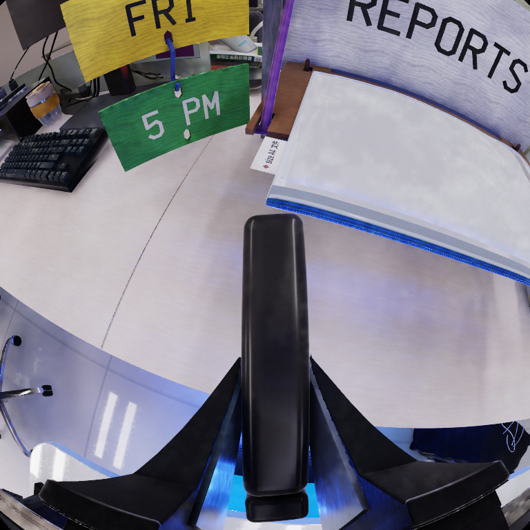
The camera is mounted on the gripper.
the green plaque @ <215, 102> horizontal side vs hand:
left
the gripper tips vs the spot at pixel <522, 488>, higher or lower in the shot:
higher
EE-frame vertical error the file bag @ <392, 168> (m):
0.079 up
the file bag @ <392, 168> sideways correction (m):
0.086 right
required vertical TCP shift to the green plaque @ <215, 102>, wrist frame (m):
0.162 up
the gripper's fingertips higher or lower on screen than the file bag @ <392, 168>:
lower
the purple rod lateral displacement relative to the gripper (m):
0.013 right
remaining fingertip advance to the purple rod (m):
0.144
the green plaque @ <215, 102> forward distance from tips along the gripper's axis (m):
0.268
